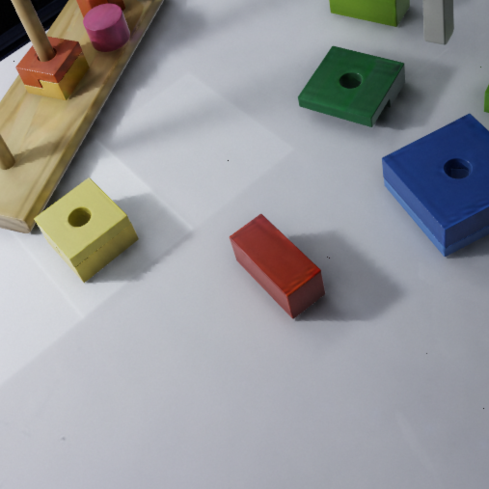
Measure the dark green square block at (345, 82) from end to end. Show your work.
Physical size ≈ 6.4 cm
Opposite edges: (313, 74), (396, 97)
Size in the image = √((396 − 313)² + (97 − 74)²) = 86 px
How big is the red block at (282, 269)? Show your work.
Physical size ≈ 6.6 cm
Opposite edges: (242, 227), (314, 302)
Size in the image = √((314 − 242)² + (302 − 227)²) = 104 px
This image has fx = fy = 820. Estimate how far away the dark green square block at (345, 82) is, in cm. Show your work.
Distance from the camera = focal length × physical size ÷ size in the image = 820 × 6.4 ÷ 86 = 61.0 cm
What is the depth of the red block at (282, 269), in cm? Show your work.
Distance from the camera = focal length × physical size ÷ size in the image = 820 × 6.6 ÷ 104 = 52.0 cm
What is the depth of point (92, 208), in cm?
57.9
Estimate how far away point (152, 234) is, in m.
0.589
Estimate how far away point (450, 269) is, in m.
0.515
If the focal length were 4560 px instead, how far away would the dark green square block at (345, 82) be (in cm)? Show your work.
Distance from the camera = focal length × physical size ÷ size in the image = 4560 × 6.4 ÷ 86 = 339.3 cm
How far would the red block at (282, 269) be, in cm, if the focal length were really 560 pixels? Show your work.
Distance from the camera = focal length × physical size ÷ size in the image = 560 × 6.6 ÷ 104 = 35.5 cm
